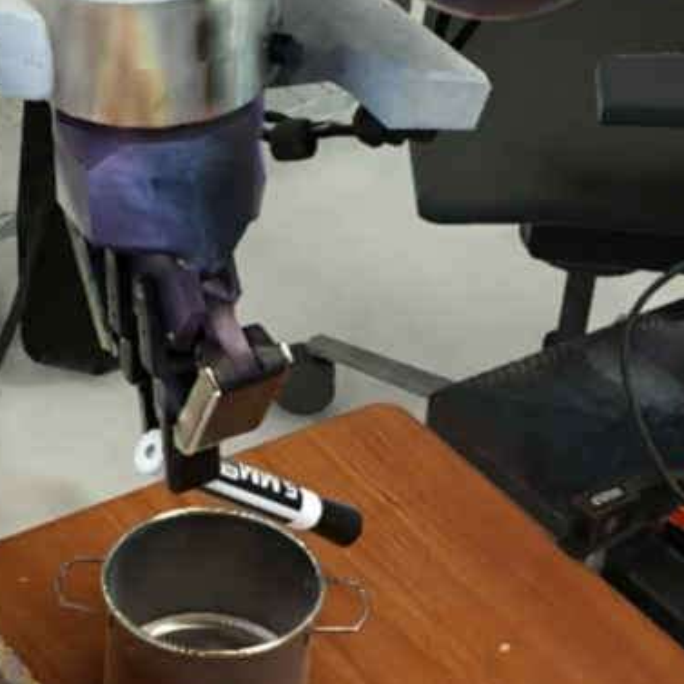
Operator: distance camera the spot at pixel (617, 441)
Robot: 116.8 centimetres
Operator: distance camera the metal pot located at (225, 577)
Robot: 97.2 centimetres
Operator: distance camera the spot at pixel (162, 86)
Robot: 68.8 centimetres
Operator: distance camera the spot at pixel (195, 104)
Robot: 69.5 centimetres
